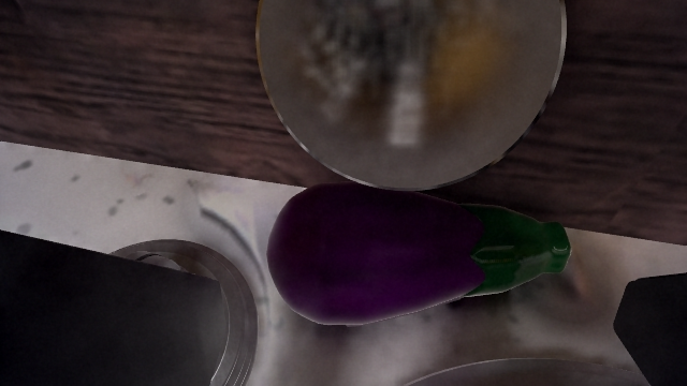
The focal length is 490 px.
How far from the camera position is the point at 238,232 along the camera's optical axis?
5.38 inches

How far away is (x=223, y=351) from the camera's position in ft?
0.364

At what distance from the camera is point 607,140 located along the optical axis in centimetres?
10.4

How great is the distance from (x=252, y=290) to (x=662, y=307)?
0.289ft

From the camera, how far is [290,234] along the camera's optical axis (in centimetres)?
10.1

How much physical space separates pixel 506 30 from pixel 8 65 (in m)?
0.126

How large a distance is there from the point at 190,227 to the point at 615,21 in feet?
0.366

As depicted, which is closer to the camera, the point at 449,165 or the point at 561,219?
the point at 449,165

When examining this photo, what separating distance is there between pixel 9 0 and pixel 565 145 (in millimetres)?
128

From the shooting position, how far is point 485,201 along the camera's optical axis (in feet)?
0.426

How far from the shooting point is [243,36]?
0.341 feet

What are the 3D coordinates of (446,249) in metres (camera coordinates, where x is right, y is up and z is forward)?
(0.021, -0.012, 0.103)

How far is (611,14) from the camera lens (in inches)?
3.22

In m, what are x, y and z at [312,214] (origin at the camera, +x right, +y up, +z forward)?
(-0.006, -0.005, 0.101)

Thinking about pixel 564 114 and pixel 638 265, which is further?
pixel 638 265

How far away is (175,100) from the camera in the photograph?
126mm

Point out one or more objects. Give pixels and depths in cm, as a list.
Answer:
- purple eggplant (337, 241): 9.8 cm
